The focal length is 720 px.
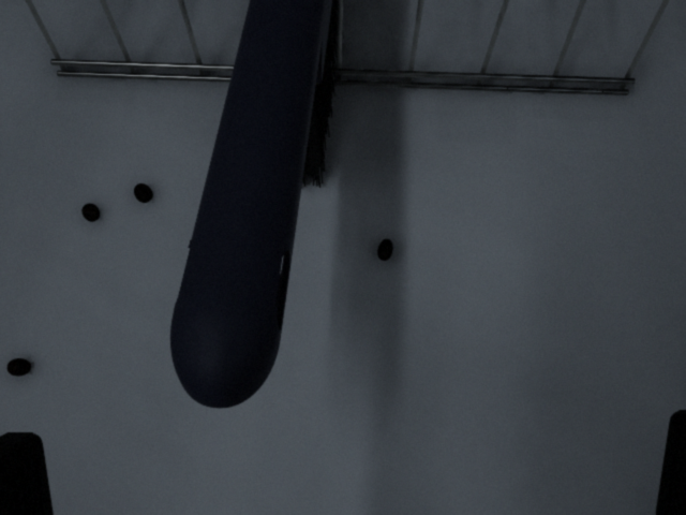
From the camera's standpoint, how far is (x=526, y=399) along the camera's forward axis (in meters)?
0.33

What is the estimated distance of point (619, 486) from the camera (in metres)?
0.32

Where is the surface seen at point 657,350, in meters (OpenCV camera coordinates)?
(0.146, 0.043, 0.335)

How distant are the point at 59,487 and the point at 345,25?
0.889 feet

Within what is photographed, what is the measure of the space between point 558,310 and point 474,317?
0.132 feet

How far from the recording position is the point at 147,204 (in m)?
0.36

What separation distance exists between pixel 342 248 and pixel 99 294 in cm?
11.8

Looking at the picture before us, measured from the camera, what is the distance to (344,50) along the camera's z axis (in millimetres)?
389

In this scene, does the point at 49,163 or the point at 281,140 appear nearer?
the point at 281,140

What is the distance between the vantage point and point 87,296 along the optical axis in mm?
344

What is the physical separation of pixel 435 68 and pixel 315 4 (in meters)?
0.15

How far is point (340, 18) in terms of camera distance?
340 millimetres

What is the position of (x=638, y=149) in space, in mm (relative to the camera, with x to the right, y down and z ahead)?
(151, -55, 370)

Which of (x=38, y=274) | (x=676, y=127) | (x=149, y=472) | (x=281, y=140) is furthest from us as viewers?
(x=676, y=127)

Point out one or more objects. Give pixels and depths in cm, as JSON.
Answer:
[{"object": "silver wire rack", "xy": [490, 76], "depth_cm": 37.0}, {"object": "grey purple brush", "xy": [218, 275], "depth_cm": 19.2}]

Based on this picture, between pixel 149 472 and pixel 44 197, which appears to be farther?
pixel 44 197

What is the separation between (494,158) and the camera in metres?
0.37

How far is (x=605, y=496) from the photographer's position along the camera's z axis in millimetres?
314
